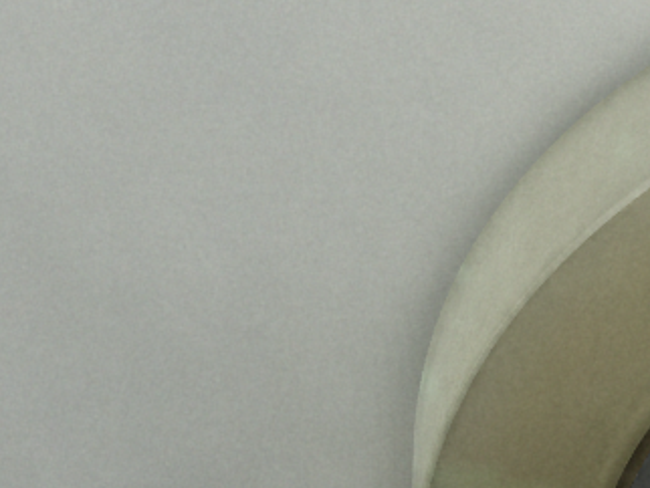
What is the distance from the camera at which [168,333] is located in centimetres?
18.5

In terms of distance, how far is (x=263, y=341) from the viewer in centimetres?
18.5

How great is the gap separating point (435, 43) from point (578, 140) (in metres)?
0.017

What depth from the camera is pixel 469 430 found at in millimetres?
159

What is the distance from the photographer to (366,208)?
0.177 metres

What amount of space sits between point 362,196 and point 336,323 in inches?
0.60

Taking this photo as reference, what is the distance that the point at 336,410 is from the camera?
7.40 inches

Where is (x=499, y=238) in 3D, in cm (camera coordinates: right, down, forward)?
(1.7, -0.1, 16.9)

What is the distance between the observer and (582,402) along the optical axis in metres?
0.157

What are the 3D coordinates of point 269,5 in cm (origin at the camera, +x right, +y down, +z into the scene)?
(-0.5, -2.3, 16.9)

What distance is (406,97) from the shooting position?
172mm

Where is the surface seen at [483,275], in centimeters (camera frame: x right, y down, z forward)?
(1.6, 0.3, 16.8)

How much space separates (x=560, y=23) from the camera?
0.551 ft

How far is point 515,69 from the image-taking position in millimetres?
170

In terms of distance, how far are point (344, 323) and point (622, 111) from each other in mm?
39
